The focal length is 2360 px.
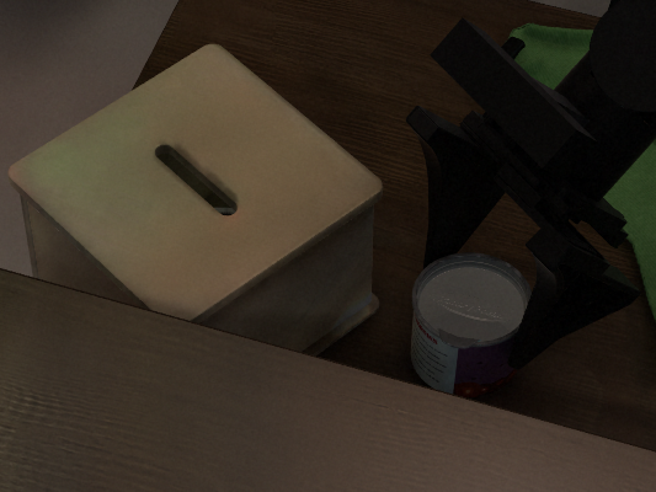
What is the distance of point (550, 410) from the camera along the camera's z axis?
130.5 cm

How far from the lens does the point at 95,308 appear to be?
3.896 ft

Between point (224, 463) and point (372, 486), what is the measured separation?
0.236ft

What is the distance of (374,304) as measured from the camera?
134.6 centimetres

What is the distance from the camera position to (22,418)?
45.12 inches

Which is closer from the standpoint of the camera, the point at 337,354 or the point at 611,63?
the point at 611,63

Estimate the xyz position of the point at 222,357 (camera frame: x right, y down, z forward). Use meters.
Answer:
(-0.053, 0.055, 1.169)

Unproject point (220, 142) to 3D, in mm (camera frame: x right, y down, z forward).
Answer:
(-58, -57, 1281)

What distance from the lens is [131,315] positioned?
1185 mm

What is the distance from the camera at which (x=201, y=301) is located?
121.2 cm

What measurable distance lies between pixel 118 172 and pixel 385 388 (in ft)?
0.69

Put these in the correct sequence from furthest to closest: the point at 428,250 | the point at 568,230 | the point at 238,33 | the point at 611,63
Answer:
the point at 238,33 → the point at 428,250 → the point at 568,230 → the point at 611,63

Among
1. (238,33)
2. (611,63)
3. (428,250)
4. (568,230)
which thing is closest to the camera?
(611,63)

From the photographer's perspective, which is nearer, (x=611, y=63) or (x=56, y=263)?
(x=611, y=63)

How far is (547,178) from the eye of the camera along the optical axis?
1.20 m

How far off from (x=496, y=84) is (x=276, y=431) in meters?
0.20

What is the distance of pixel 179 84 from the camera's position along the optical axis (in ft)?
4.29

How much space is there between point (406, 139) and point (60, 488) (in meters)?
0.40

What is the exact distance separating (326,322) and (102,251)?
0.15 m

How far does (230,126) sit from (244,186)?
0.04 meters

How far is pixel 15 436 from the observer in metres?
1.14

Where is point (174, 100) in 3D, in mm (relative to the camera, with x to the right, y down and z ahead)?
(-85, -81, 1300)

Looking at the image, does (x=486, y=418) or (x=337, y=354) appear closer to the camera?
(x=486, y=418)
